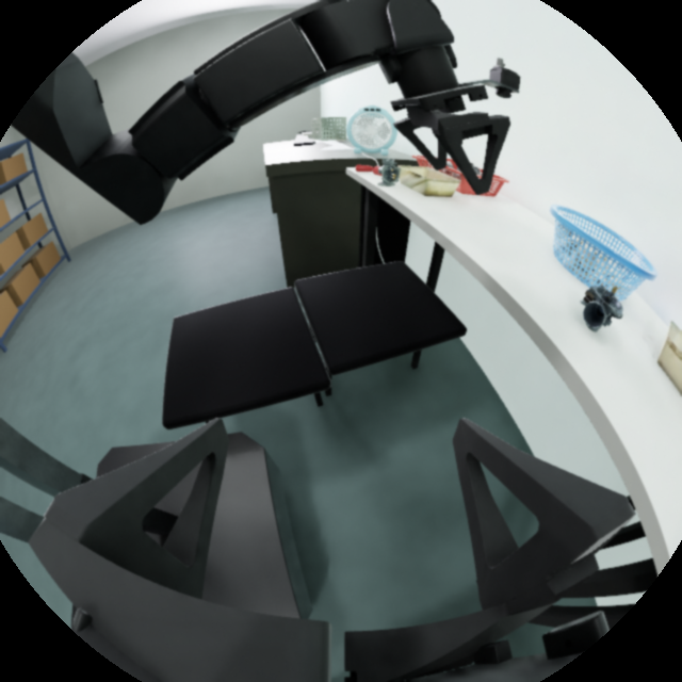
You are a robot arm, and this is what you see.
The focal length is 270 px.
Estimate the true distance between the blue plastic basket @ [635, 268] and the light blue desk fan @ [367, 139].
The blue plastic basket @ [635, 268] and the light blue desk fan @ [367, 139] are 53.1 inches apart.
Compute the norm of the vector from the surface at [357, 222] to the black stool @ [398, 306].
Measured in 3D, the distance from the surface at [357, 222] to the black stool @ [398, 306] is 30.1 inches.
what depth is the blue plastic basket @ [635, 268] at
The distance from the camera to the blue plastic basket @ [635, 268] is 9.9 inches.
Where along the depth axis is the light blue desk fan @ [367, 139], counting from the camera?
Along the camera's viewing axis, the light blue desk fan @ [367, 139] is 45.3 inches out.
Measure the straight-line distance from the surface at [230, 413] to the surface at [226, 449].
In the real scene, the surface at [230, 413] and the surface at [226, 449] are separated by 21.2 inches, point to point.
